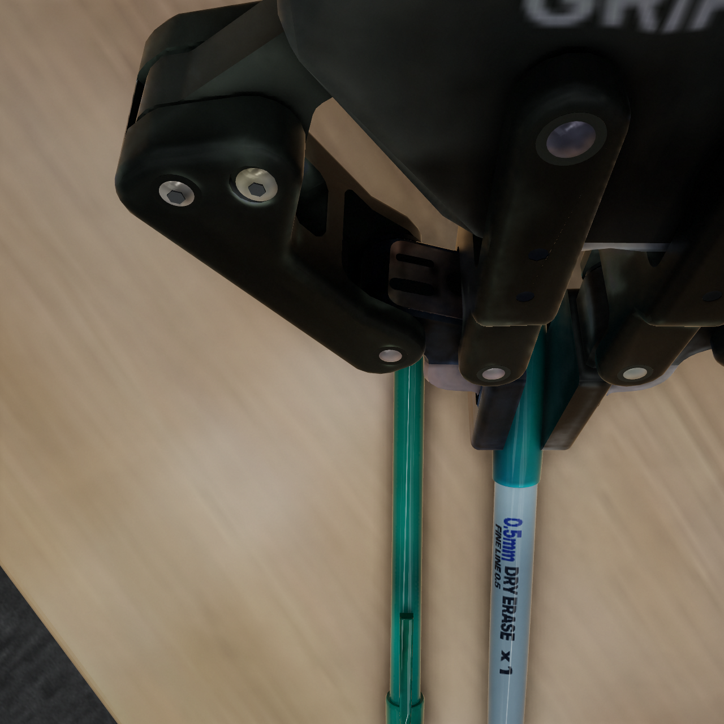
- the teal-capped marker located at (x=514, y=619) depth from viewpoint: 16.9cm
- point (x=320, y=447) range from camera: 18.0cm
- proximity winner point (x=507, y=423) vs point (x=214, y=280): Point (x=507, y=423)
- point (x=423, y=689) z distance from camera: 18.9cm
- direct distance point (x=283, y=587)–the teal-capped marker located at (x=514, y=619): 6.0cm
